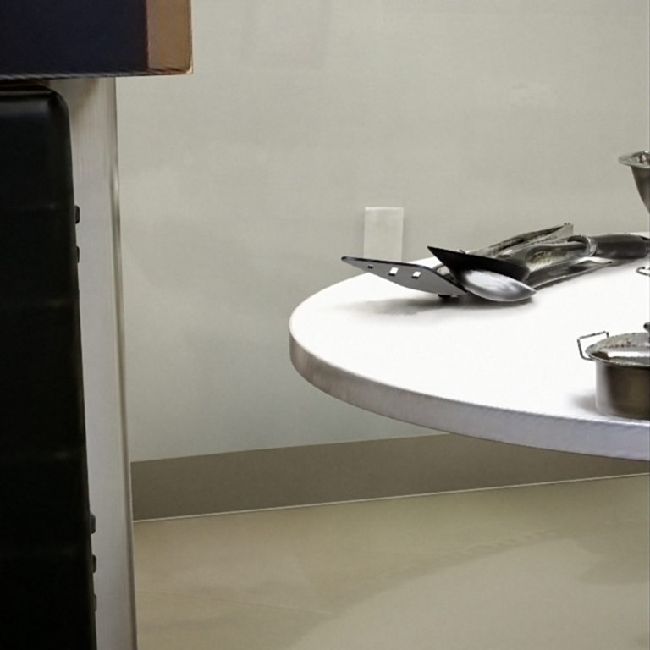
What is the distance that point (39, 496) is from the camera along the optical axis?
2.07 m

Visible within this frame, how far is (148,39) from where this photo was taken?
2.04 metres

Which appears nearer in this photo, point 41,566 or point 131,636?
point 41,566

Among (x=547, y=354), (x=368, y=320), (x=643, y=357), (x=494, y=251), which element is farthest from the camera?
(x=494, y=251)

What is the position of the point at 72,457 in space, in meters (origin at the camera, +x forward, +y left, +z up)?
(2.074, 0.208, -0.109)

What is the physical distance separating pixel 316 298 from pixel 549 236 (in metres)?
0.27

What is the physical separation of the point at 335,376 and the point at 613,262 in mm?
501

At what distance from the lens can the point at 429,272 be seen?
202.3cm

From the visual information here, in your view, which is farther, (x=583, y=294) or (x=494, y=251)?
(x=494, y=251)

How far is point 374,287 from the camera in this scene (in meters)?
2.17

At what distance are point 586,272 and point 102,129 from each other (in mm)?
497

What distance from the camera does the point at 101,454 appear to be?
244.8 centimetres

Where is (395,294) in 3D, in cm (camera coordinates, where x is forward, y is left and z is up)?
(213.5, -6.0, 2.6)

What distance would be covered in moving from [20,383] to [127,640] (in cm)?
50.9

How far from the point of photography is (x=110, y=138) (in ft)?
7.88

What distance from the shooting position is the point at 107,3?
6.638 feet

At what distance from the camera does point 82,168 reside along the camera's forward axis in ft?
7.87
